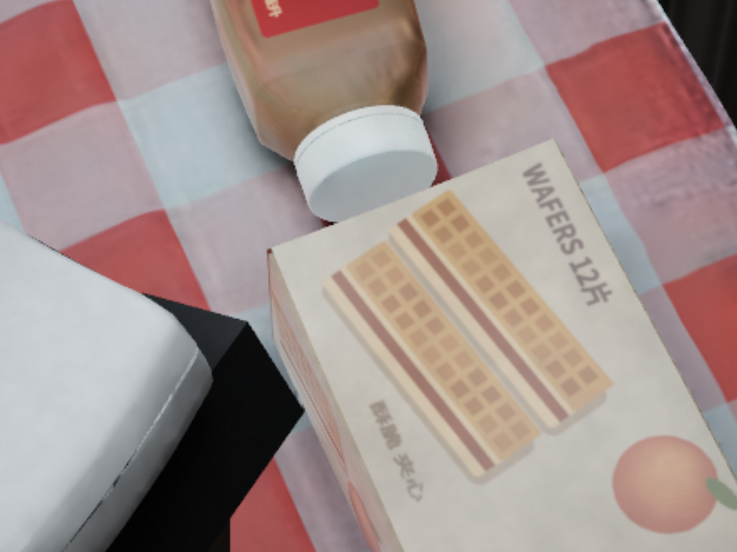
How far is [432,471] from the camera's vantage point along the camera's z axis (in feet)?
2.001

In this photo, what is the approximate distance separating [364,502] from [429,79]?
152 mm

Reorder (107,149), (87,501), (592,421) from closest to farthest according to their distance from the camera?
1. (87,501)
2. (592,421)
3. (107,149)

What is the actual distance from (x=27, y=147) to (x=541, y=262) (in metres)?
0.171

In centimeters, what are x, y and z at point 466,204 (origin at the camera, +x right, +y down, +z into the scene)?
(2.6, -1.9, 64.5)

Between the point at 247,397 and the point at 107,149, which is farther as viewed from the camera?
the point at 107,149

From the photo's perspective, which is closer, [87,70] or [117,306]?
[117,306]

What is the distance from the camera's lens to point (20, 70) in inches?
28.69

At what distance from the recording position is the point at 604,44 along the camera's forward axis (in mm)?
726

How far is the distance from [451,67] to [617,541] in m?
0.184

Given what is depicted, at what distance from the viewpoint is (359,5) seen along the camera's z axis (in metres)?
0.686

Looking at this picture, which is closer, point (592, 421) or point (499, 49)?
point (592, 421)

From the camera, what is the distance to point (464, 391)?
0.620m

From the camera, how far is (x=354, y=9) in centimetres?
68.5

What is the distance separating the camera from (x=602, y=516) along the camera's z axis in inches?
23.78

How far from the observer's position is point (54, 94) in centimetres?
72.4

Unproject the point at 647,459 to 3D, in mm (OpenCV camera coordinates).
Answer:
(71, 46, 611)

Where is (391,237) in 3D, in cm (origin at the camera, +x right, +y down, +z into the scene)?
(0.6, -1.0, 64.1)

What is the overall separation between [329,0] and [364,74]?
25mm

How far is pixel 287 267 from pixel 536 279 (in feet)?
0.215

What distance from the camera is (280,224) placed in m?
0.703

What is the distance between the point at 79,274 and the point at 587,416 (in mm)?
252

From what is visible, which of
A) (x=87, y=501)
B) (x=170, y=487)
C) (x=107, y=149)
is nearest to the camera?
(x=87, y=501)
